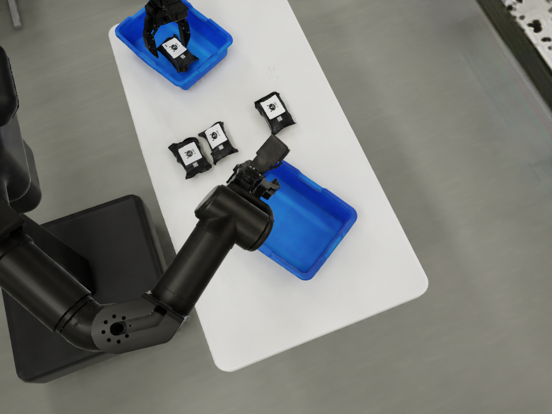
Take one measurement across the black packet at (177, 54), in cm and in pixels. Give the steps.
Physical size ≈ 11.0 cm
Edge pixels: (164, 40), (188, 65)
Size in the image = √((188 − 164)² + (65 − 40)²) = 35 px
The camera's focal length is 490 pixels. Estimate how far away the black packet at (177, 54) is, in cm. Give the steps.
Distance = focal length × physical size ÷ size in the image = 490 × 11.0 ÷ 35 = 154.0 cm
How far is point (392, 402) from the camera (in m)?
1.90
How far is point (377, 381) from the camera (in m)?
1.93
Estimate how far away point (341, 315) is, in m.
1.28
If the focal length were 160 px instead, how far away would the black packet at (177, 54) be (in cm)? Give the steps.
Distance = focal length × physical size ÷ size in the image = 160 × 11.0 ÷ 35 = 50.3 cm
